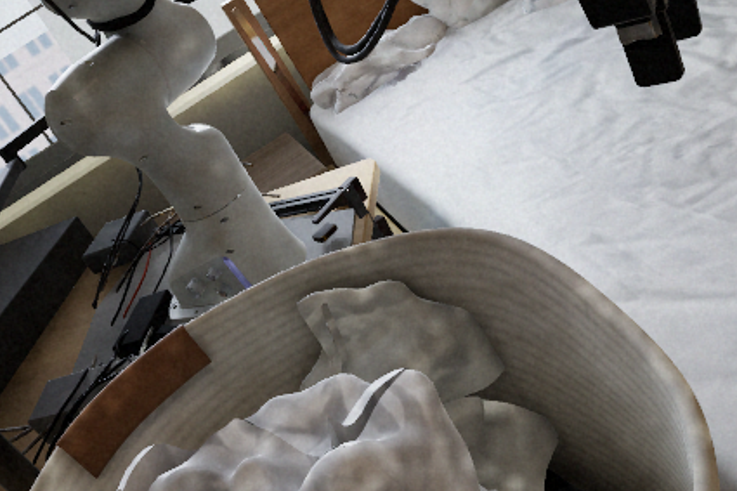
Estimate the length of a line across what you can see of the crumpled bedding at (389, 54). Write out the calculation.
Real size ≈ 38.0 cm
Edges: (315, 102), (441, 21)
Size in the image = √((441 - 315)² + (102 - 21)²) = 150 px
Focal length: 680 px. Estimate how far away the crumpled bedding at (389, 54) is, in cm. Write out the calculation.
Distance = focal length · real size / size in the image = 680 · 38.0 / 150 = 172.3 cm
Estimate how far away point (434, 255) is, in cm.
49.8
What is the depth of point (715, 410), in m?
0.64
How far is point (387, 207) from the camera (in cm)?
154.7
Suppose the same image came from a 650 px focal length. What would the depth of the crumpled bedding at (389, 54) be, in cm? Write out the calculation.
Distance = focal length · real size / size in the image = 650 · 38.0 / 150 = 164.7 cm
